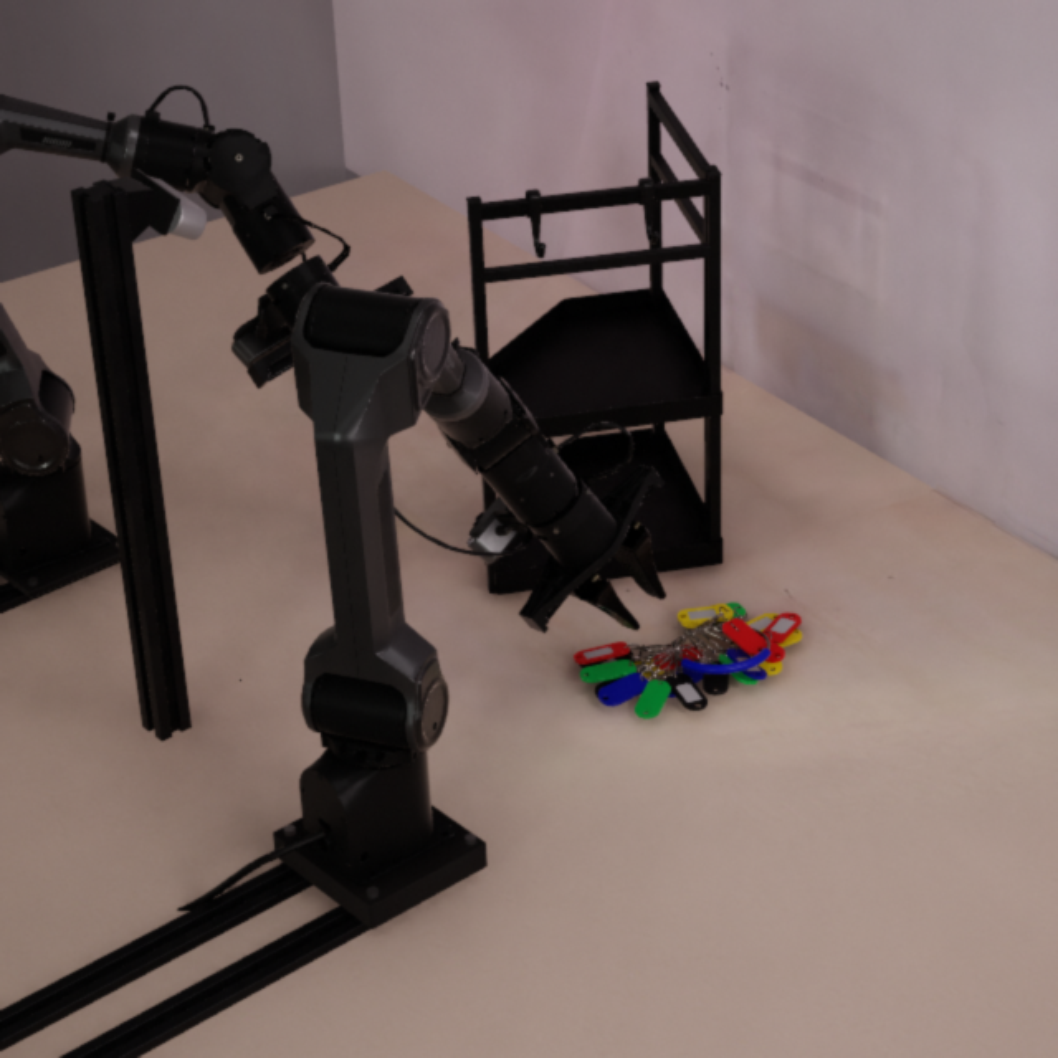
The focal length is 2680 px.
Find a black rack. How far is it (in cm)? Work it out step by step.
Location: (607, 356)
Endpoints: (474, 327), (720, 327)
Size in the image = 720 - 474 = 246 px
Real size ≈ 21.5 cm
Distance = focal length × real size / size in the image = 2680 × 21.5 / 246 = 234.2 cm
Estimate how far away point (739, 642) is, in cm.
227.7
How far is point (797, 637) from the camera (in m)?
2.303
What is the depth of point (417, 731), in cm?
194.6
